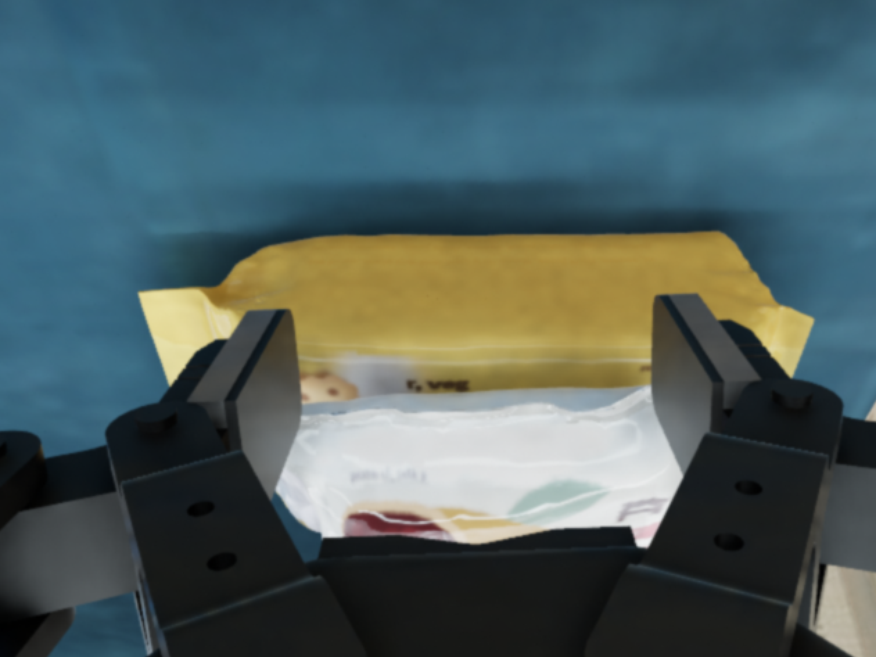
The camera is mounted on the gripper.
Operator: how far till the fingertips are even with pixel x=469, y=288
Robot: 4.9 cm.
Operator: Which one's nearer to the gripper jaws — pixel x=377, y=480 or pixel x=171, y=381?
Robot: Pixel x=377, y=480.
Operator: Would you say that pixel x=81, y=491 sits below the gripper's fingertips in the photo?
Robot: Yes.
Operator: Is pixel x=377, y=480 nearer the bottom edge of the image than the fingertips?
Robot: Yes.
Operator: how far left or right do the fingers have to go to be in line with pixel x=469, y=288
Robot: Left 0.1 cm.
